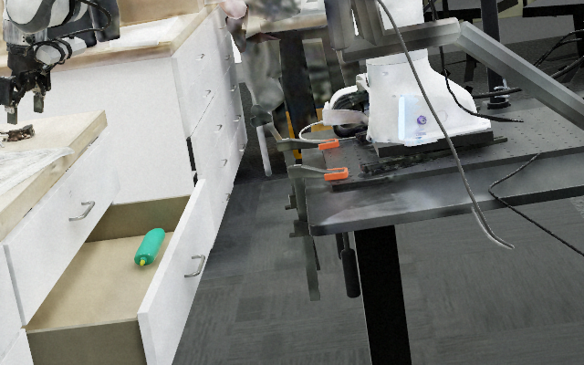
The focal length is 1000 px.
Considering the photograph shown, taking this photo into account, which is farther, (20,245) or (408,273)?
(408,273)

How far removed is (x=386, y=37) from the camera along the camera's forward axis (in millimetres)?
1196

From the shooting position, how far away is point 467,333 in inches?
112.13

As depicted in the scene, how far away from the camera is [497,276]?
10.477ft

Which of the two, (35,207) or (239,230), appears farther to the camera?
(239,230)

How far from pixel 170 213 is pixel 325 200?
720 millimetres

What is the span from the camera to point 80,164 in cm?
203.2

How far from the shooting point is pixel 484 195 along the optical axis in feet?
5.155

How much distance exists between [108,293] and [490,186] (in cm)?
82.9

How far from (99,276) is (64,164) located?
0.279 metres

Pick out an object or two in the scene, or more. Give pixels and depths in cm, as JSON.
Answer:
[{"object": "green plastic bottle", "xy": [145, 256], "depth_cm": 210.4}]

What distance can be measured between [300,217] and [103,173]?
616 mm

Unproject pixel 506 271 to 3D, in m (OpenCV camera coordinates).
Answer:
(0.694, 0.287, 3.224)

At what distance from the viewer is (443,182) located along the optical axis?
1.664 m

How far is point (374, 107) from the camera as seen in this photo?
70.20 inches

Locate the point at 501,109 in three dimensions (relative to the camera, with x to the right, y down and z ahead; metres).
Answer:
(0.435, -0.153, 2.073)

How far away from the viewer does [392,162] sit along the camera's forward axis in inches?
68.06

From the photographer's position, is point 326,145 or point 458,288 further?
point 458,288
